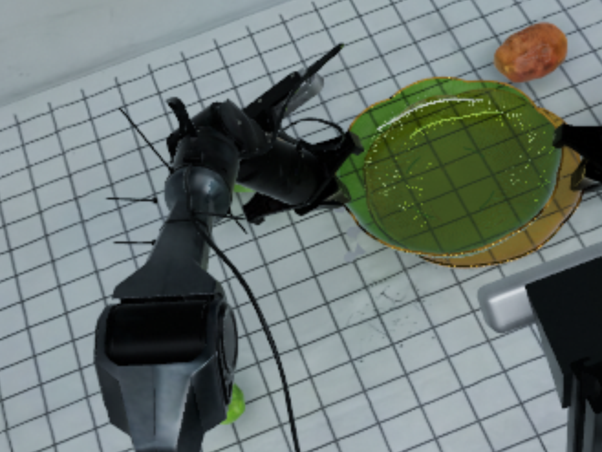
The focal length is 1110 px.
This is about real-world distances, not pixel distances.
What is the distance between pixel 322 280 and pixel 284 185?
0.202 m

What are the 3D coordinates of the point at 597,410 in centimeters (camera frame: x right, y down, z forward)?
(14.3, 8.9, 53.2)

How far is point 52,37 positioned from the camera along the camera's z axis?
1.442 m

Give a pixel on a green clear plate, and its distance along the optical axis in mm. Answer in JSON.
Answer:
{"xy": [471, 167], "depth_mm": 1235}

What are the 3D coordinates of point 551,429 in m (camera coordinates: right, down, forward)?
(0.251, 0.203, 1.105)

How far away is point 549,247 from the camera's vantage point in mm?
1223

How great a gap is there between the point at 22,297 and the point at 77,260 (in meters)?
0.077

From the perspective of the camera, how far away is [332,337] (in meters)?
1.210

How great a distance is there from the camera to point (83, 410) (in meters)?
1.214

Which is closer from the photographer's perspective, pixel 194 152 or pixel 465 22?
pixel 194 152

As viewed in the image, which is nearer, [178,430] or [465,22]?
[178,430]

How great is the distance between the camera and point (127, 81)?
148.3 cm

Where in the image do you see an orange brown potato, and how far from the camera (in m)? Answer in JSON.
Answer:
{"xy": [516, 64], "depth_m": 1.321}

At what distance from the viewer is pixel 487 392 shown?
114.1 cm

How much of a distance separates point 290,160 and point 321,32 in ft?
1.437

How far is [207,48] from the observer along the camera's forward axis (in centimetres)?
149.1

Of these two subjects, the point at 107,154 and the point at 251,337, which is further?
the point at 107,154

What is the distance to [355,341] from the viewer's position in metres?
1.202

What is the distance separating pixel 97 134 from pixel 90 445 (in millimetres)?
434
